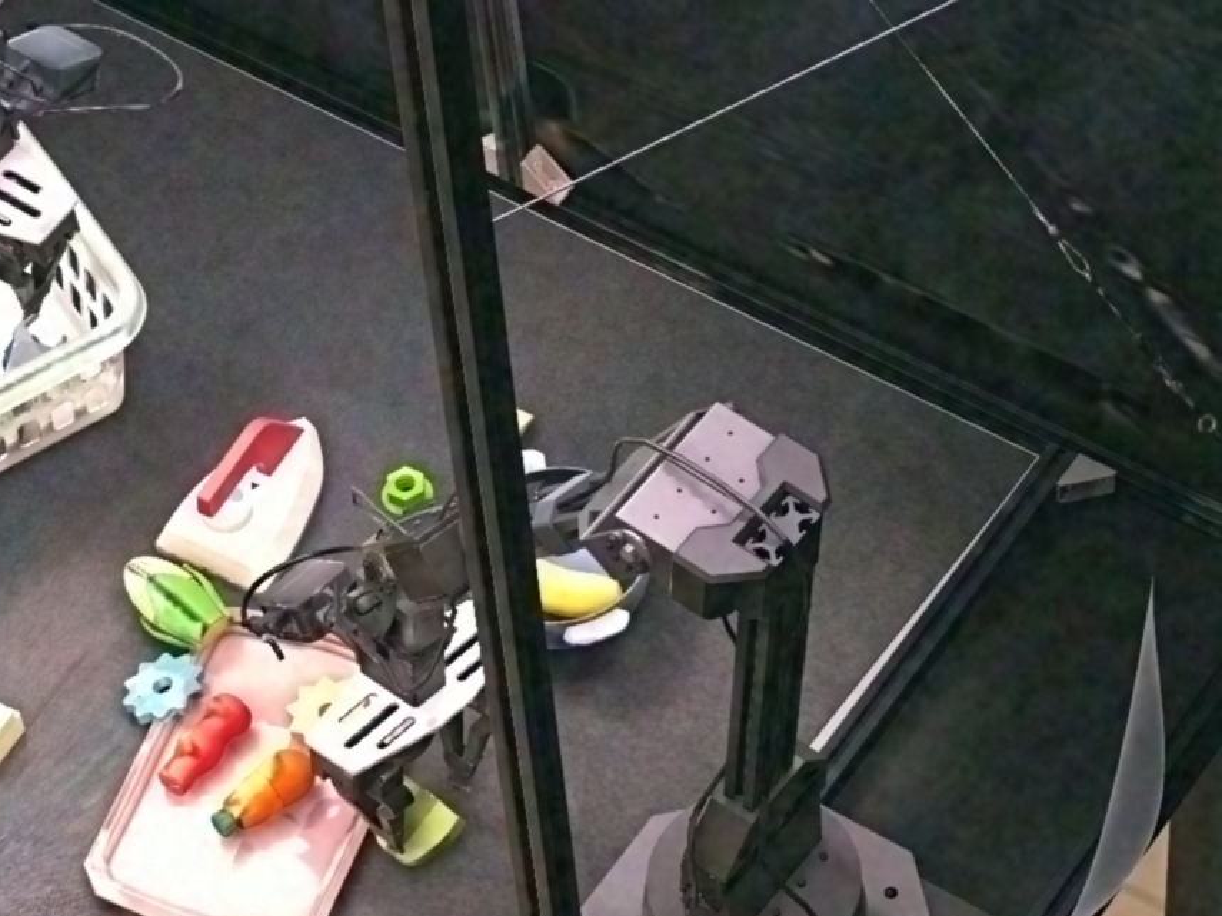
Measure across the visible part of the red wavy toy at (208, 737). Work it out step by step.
True size ≈ 7.1 cm
Edge pixels: (166, 787), (241, 700)
Size in the image = √((241 − 166)² + (787 − 700)²) = 115 px
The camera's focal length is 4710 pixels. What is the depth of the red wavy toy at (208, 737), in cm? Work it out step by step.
Distance = focal length × true size / size in the image = 4710 × 7.1 / 115 = 290.8 cm
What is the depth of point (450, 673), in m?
2.766
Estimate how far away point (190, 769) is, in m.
2.885
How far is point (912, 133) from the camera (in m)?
2.842
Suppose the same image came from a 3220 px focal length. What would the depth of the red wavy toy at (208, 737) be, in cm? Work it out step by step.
Distance = focal length × true size / size in the image = 3220 × 7.1 / 115 = 198.8 cm
